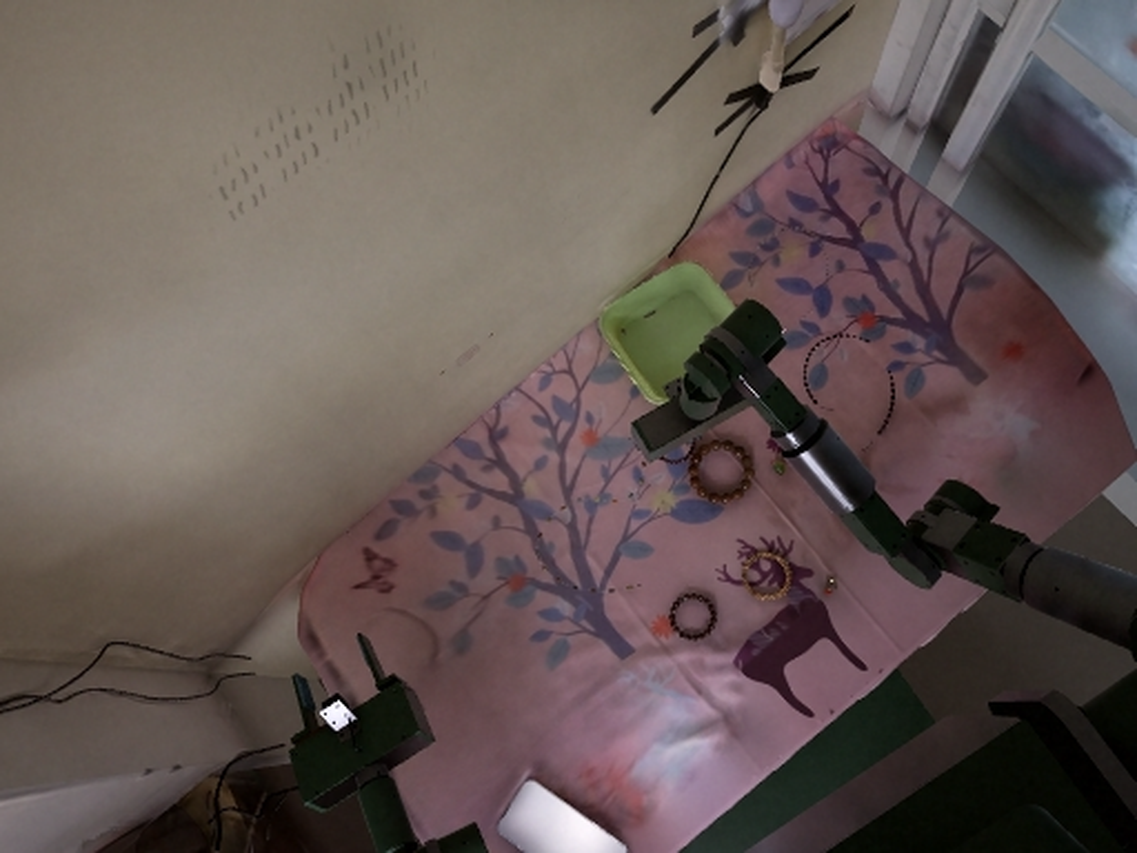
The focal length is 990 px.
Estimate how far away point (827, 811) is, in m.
0.786
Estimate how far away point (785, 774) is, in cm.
150.5
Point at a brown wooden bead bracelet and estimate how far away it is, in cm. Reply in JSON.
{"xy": [696, 469], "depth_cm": 136.3}
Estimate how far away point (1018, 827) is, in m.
0.512
